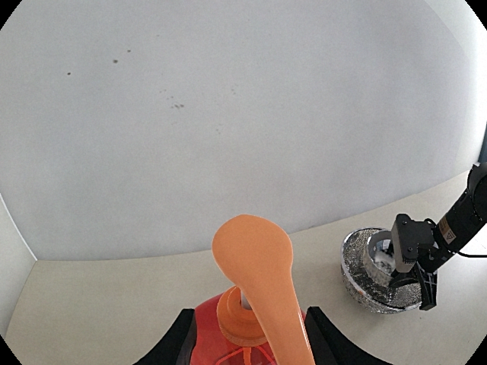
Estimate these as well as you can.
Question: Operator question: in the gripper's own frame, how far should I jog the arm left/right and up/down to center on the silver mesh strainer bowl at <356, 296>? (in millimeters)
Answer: 182 mm right; 139 mm down

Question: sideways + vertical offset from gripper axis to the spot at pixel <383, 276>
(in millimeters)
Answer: 243 mm right; 117 mm down

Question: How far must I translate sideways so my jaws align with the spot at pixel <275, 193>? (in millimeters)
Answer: 61 mm right

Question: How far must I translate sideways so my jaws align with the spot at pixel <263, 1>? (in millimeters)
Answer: 28 mm right

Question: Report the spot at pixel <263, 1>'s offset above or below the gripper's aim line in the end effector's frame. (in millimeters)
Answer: 350 mm up

